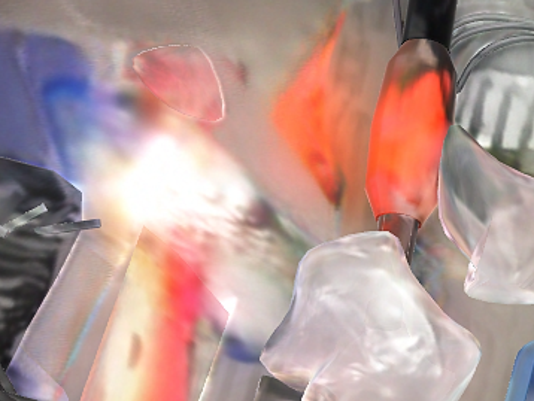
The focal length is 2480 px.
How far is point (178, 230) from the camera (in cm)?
194.1
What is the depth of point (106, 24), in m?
2.006
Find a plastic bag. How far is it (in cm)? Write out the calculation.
Pixel: (354, 289)
Endpoints: (304, 393), (429, 295)
Apparent size = sqrt((429 - 304)^2 + (393 - 295)^2) = 159 px
Physical size ≈ 11.4 cm
Depth = focal length * physical size / apparent size = 2480 * 11.4 / 159 = 177.8 cm
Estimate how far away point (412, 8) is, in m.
1.966
